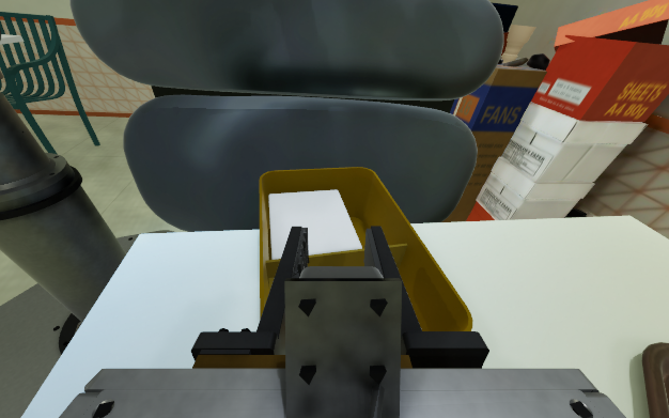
Between pixel (531, 417) and the red paper carton at (574, 79), the one closer to the camera is pixel (531, 417).
The image puts the white paper carton at (576, 152) at a depth of 93.2 centimetres.
distance from the red paper carton at (574, 79) to the white paper carton at (576, 152) is roughly 25.6 centimetres
The estimated depth of pixel (511, 382) from the camera is 6.9 centimetres.
The depth of pixel (369, 216) is 32.6 centimetres.
Comparing pixel (484, 194) with pixel (437, 350), the nearer to the camera is pixel (437, 350).
Pixel (208, 171) is at a depth of 55.4 centimetres.
